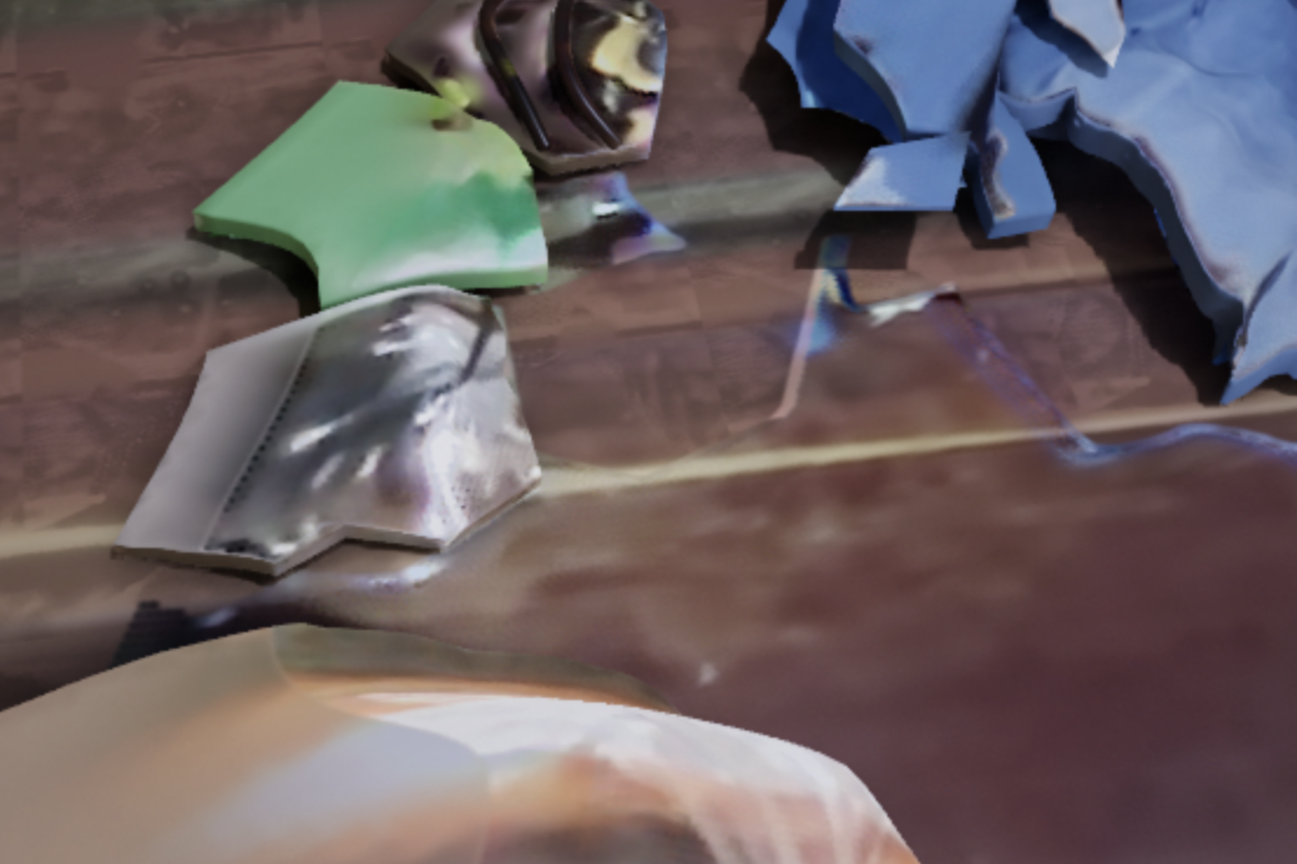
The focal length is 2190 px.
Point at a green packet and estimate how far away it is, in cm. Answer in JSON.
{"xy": [406, 221], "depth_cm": 74.2}
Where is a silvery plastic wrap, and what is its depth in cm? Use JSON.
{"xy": [272, 410], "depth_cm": 70.9}
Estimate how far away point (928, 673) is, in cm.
66.3
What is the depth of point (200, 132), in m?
0.801
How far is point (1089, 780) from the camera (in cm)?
64.1
